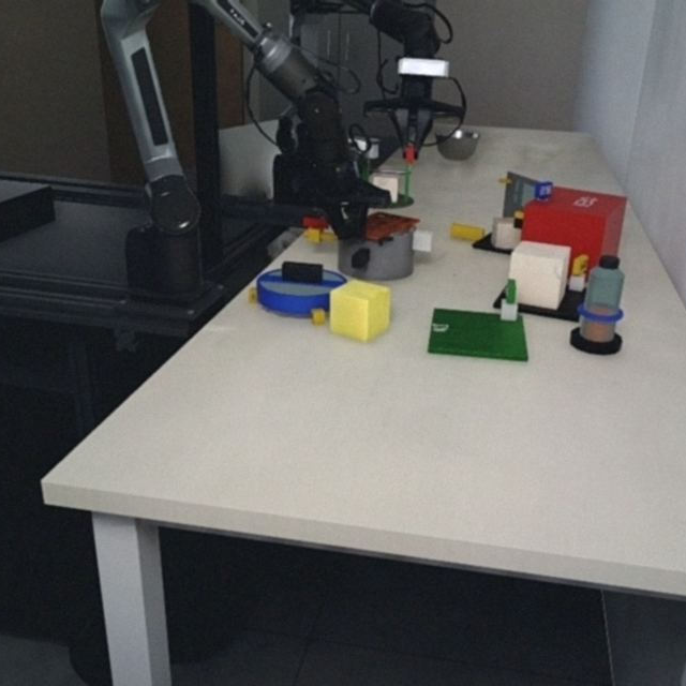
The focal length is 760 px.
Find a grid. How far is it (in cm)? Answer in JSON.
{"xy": [388, 224], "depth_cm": 128.7}
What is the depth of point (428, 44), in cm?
126.9
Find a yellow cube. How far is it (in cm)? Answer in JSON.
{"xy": [348, 308], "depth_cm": 102.1}
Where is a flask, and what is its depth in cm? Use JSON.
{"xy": [596, 307], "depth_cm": 102.6}
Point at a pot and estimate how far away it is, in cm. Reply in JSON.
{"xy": [388, 253], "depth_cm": 124.5}
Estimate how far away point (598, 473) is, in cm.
76.5
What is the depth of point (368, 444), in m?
0.787
